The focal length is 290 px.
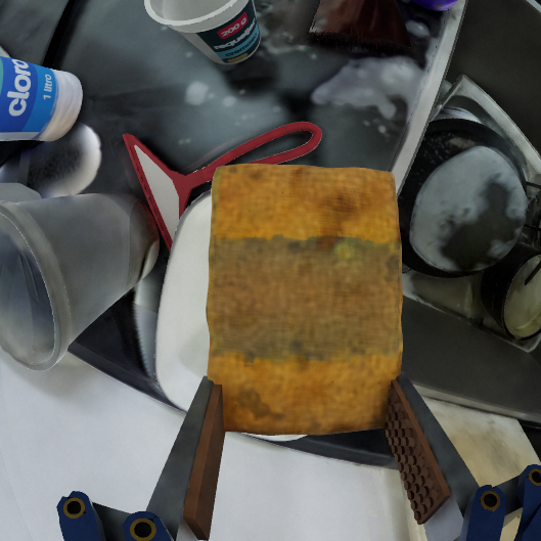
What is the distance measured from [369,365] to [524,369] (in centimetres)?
69.3

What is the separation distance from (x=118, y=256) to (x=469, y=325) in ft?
2.456

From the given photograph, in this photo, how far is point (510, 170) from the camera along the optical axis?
0.389 m

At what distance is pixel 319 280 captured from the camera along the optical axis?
98 mm

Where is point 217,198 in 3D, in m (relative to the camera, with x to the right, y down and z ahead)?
(-0.019, -0.026, 0.102)

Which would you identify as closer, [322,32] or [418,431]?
[418,431]

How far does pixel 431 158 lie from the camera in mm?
474

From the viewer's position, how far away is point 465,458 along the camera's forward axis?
0.688 ft

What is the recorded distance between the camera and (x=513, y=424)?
11.07 inches

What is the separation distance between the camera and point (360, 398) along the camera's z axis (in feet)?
0.305

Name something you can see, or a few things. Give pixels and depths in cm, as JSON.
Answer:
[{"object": "white bleach bottle", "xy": [29, 90], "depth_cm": 15.3}, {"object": "red squeegee", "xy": [169, 186], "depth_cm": 23.6}, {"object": "grey plastic container", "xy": [41, 289], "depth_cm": 20.5}, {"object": "white plastic cup", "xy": [221, 26], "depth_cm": 13.7}]

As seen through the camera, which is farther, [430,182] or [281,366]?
[430,182]

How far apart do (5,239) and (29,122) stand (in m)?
0.113

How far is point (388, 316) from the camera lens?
9.6 cm

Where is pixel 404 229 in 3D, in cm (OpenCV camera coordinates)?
(28.4, -8.9, 56.3)

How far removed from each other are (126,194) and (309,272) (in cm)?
22.5

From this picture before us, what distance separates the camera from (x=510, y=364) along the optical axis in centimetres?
45.5
